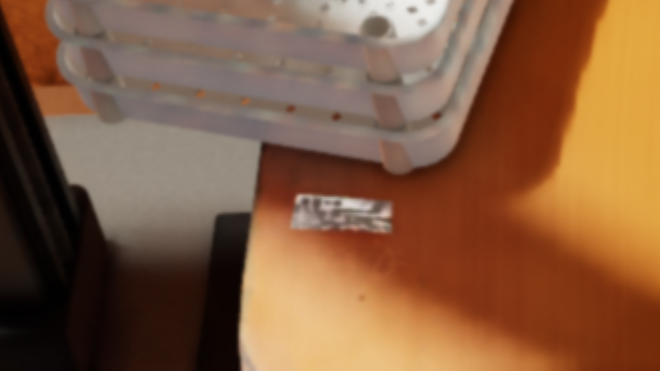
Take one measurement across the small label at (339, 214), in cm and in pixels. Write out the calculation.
Physical size ≈ 6.5 cm
Endpoints: (293, 211), (391, 218)
Size in pixels = sqrt((391 - 293)^2 + (218 - 211)^2) = 98 px
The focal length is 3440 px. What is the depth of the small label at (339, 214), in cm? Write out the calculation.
Depth = focal length * physical size / size in pixels = 3440 * 6.5 / 98 = 228.2 cm
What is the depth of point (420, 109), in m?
2.178
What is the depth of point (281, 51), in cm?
218.3
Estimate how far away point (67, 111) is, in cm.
329.1
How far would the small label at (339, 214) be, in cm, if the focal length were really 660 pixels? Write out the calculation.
Depth = focal length * physical size / size in pixels = 660 * 6.5 / 98 = 43.8 cm
